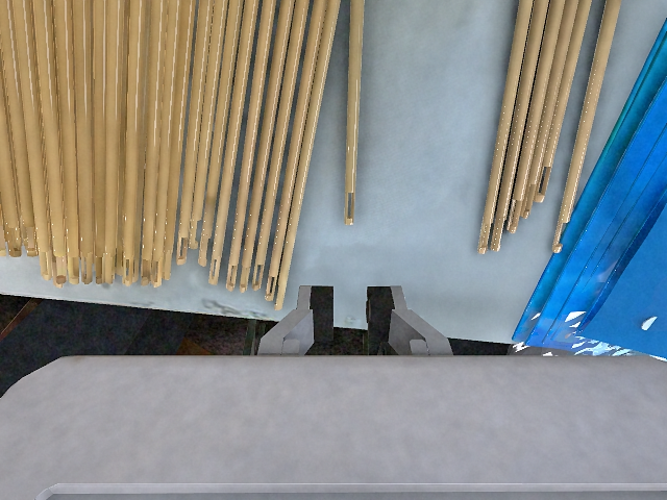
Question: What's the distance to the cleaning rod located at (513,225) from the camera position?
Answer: 0.225 m

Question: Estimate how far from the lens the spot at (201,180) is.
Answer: 0.210 m

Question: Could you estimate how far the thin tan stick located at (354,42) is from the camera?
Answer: 0.170 m

